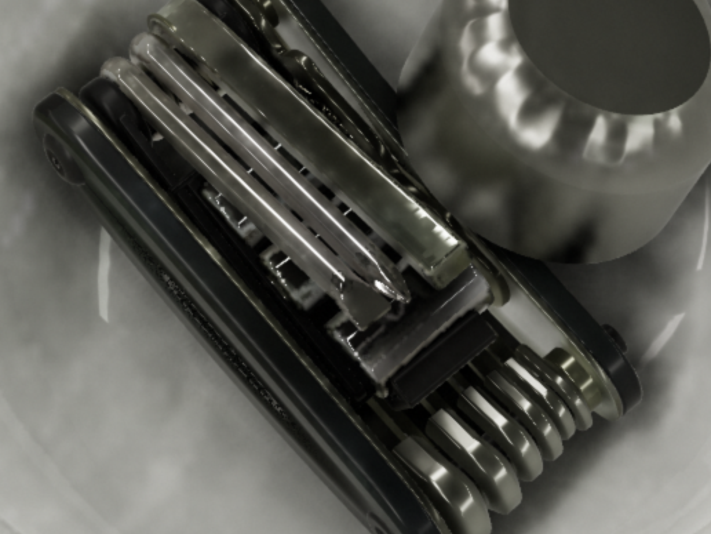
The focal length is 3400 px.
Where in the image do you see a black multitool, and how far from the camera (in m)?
(345, 269), 0.467 m

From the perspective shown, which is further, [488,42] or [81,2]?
[81,2]

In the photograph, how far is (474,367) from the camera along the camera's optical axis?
0.492 m

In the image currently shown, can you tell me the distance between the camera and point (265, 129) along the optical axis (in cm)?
48.5

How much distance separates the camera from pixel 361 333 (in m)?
0.472

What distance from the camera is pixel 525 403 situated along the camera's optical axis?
1.576ft

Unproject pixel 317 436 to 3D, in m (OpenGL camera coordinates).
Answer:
(-0.005, -0.024, -0.476)

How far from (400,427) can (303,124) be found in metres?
0.047

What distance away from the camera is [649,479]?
1.589 ft

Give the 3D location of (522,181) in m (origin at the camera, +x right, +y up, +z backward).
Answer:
(0.023, 0.012, -0.467)

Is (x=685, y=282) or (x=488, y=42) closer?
(x=488, y=42)

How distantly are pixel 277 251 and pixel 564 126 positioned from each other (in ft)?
0.153

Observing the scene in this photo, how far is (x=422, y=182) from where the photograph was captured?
1.600 ft

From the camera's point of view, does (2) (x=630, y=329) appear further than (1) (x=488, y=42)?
Yes

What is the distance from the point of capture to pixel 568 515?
1.597 feet

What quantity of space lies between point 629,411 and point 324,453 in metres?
0.047

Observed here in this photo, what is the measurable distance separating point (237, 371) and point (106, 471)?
0.024 metres

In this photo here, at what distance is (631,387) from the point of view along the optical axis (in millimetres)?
481
